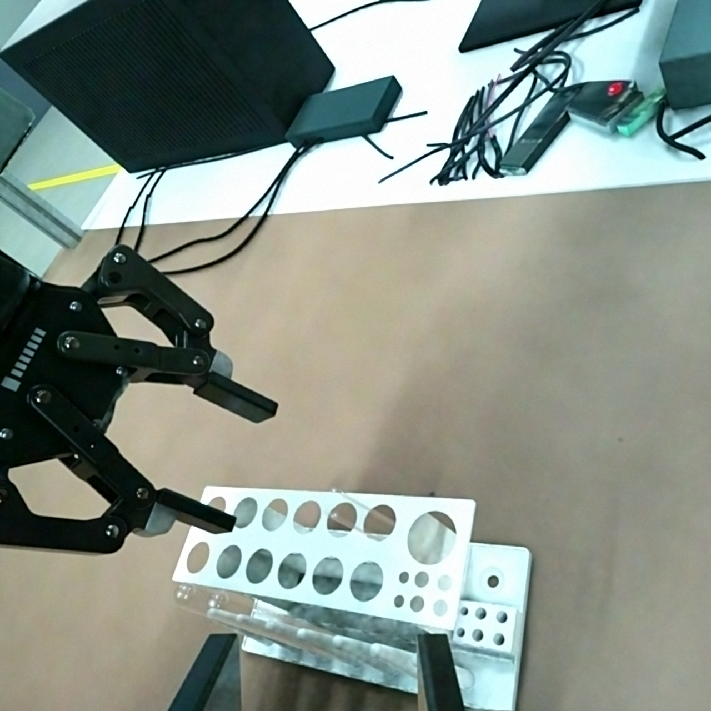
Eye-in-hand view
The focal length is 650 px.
What distance separates the hub at (356, 110) from the camera?
Options: 12.1 in | 32.8 in | 19.9 in
32.8 in
How far away from the viewer does pixel (18, 485) sit?
Options: 60.1 in | 107.2 in | 33.7 in
33.7 in
Say the depth of the adapter at (534, 139).
Options: 24.9 in | 54.2 in
24.9 in
How far does the camera sit from pixel (348, 547)?
Options: 32.8 in | 15.7 in
15.7 in
Which of pixel (494, 552) and pixel (367, 189) is the camera farther from?
Options: pixel (494, 552) | pixel (367, 189)
pixel (367, 189)
How much extra depth does pixel (387, 607) have over pixel (119, 464)?
Options: 3.6 in | 10.8 in | 6.3 in
3.6 in
